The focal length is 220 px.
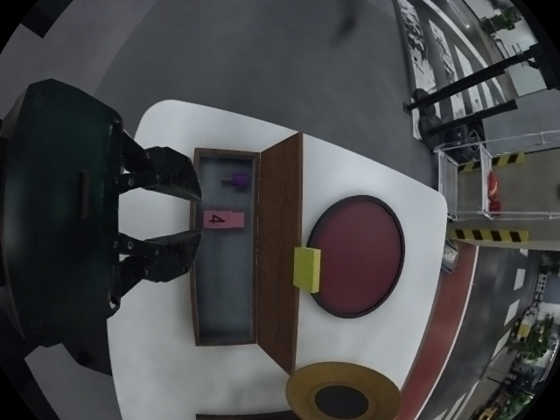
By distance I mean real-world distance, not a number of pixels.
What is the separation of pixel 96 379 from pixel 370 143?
2.319m

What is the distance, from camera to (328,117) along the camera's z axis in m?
1.223

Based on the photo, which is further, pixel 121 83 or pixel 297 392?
pixel 121 83

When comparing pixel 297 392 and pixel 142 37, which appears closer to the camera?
pixel 297 392

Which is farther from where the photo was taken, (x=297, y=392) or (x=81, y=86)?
(x=81, y=86)

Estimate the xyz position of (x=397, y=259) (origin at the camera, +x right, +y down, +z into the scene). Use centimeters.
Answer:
(20.3, 8.5, 33.8)

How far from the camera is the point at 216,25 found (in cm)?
101.3

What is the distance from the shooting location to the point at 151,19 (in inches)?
34.38

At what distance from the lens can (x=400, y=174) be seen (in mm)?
356

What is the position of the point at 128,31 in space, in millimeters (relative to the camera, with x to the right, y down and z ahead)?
(-958, -1124, 827)

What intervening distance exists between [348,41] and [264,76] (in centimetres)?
87.9

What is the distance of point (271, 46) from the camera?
44.27 inches

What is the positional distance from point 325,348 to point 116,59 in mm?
1595

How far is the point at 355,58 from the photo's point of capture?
52.64 inches

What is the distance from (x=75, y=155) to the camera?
47 millimetres

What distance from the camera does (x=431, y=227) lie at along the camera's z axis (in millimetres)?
383

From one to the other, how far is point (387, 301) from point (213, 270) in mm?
299
